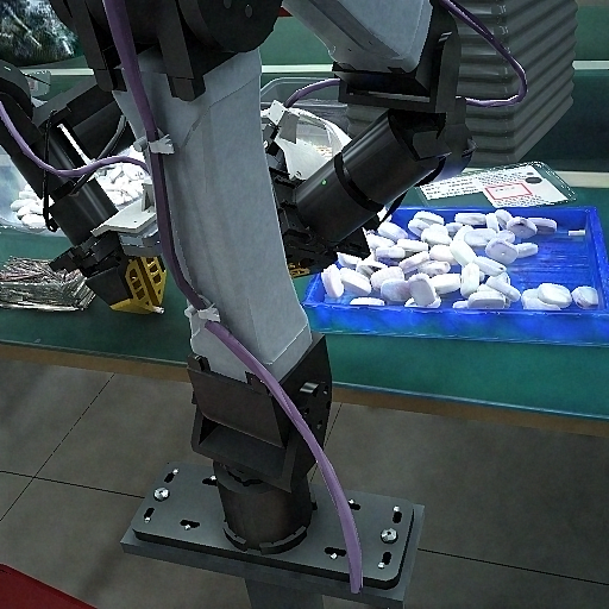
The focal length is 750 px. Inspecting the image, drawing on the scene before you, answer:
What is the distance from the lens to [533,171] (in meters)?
0.97

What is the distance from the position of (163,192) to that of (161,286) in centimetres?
41.8

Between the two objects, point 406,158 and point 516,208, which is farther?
point 516,208

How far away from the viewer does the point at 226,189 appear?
1.243ft

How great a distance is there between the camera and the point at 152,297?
2.567ft

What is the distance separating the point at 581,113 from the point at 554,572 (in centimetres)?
79.1

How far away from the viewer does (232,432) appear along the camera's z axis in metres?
0.52

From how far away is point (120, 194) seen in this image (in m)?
1.02

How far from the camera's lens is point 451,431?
164.6cm

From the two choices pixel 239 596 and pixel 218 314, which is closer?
pixel 218 314

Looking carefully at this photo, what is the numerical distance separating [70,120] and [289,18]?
118.0 cm

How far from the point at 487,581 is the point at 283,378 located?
3.426ft

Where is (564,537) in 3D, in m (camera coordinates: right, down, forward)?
(0.481, 0.431, 1.392)

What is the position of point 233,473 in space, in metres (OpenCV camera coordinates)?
(-0.047, 0.112, 0.496)

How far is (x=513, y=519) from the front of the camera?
143.7cm

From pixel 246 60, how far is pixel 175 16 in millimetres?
53

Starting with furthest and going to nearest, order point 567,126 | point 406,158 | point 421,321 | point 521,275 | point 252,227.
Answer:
point 567,126, point 521,275, point 421,321, point 406,158, point 252,227

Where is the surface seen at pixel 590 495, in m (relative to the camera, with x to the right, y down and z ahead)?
(0.557, 0.372, 1.463)

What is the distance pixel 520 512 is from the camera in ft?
4.75

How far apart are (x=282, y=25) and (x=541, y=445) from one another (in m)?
1.09

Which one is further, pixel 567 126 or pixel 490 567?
pixel 490 567

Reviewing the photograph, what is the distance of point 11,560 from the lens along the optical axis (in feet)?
4.88

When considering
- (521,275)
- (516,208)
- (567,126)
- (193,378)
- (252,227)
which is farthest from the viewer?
(567,126)
